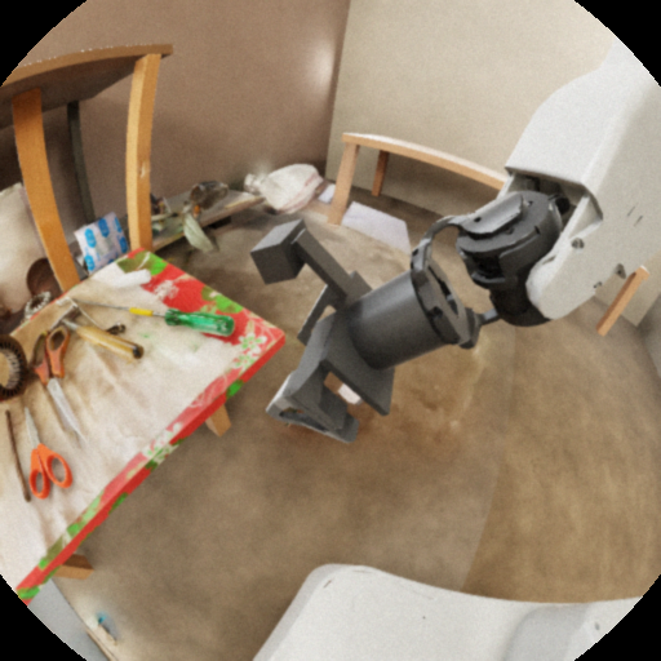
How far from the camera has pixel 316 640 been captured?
0.17 meters

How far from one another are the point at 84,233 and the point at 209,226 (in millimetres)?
826

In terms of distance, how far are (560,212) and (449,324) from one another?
0.308 feet

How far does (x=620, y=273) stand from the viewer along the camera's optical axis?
95 millimetres

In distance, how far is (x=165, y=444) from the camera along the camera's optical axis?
249 mm

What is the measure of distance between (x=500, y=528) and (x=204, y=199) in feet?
4.74

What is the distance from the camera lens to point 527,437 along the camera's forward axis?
64.8cm

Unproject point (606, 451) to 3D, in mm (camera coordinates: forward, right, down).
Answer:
(598, 984, 431)

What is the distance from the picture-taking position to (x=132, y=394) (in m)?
0.28

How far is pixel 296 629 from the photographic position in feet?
0.57

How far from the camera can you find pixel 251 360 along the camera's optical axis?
13.73 inches

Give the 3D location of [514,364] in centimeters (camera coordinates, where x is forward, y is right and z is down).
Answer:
(86.1, 65.8, 12.2)

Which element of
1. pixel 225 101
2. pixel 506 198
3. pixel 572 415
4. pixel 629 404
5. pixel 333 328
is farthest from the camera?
pixel 225 101

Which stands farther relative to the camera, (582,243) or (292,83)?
(292,83)

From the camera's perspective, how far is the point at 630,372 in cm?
92.7

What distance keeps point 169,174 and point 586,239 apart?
4.995 feet

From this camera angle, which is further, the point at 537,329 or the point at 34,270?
the point at 537,329
